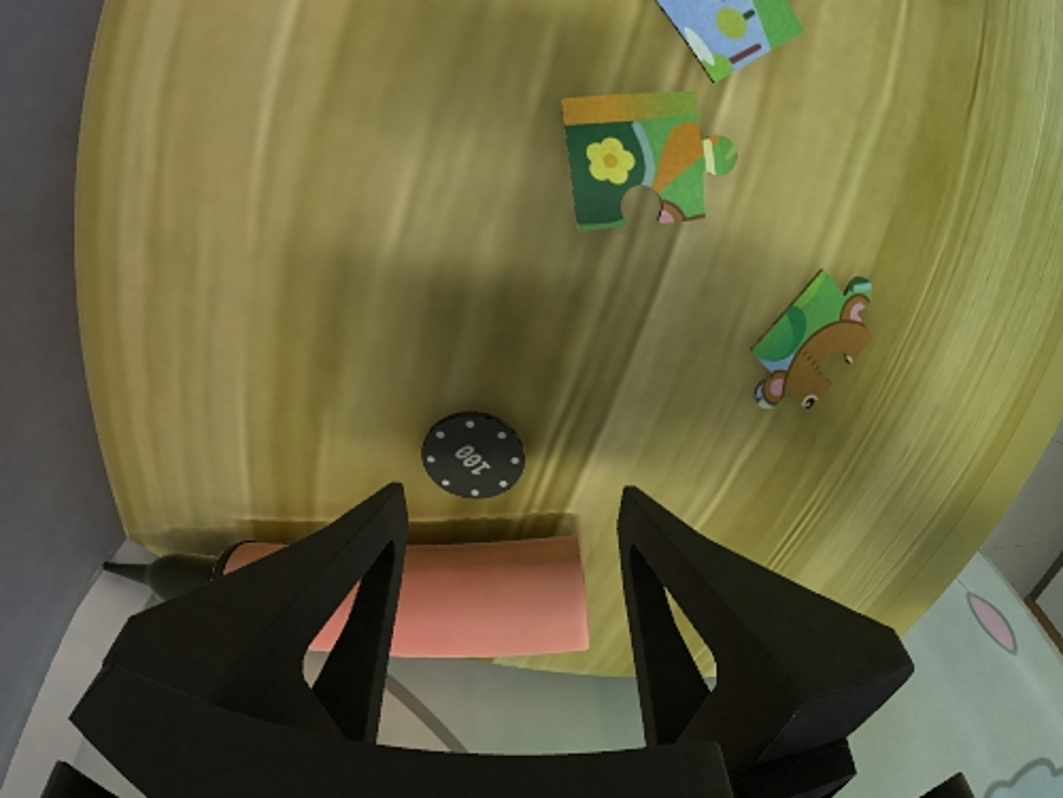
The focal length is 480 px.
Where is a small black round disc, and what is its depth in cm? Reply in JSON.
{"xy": [462, 464], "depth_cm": 17.7}
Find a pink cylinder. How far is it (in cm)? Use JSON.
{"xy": [494, 592], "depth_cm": 16.0}
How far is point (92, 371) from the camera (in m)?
0.162
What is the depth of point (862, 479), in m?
0.193
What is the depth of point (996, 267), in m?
0.147
